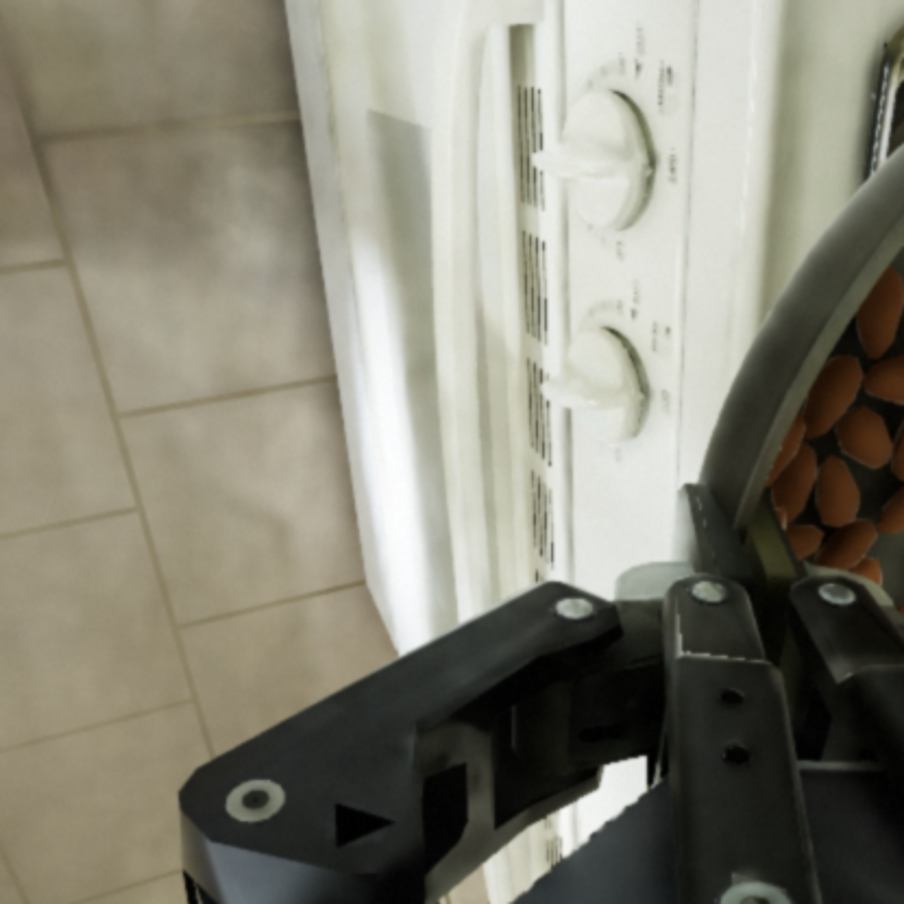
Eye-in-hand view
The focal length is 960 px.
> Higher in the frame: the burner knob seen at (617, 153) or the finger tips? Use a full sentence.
The burner knob seen at (617, 153) is higher in the frame.
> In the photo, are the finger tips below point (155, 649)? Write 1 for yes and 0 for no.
0.
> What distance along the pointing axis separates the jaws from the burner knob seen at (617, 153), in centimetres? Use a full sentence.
The gripper's remaining advance to be level with the burner knob seen at (617, 153) is 22.5 centimetres.
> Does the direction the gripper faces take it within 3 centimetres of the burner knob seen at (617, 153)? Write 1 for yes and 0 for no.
0
